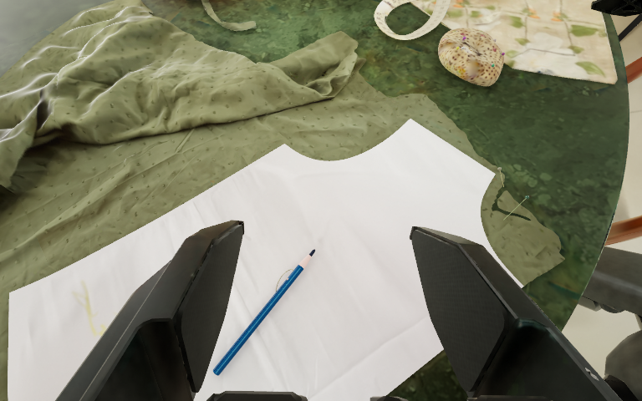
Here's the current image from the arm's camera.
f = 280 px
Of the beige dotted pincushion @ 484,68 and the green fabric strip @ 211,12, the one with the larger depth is the green fabric strip.
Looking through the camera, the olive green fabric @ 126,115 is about 0.335 meters away.
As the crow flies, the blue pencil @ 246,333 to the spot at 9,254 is 0.254 meters.
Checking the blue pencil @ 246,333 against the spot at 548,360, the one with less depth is the spot at 548,360.
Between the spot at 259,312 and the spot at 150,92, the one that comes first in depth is the spot at 259,312.
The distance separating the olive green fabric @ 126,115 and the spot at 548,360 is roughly 0.412 meters.
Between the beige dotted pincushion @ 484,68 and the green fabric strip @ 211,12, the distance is 0.392 meters.
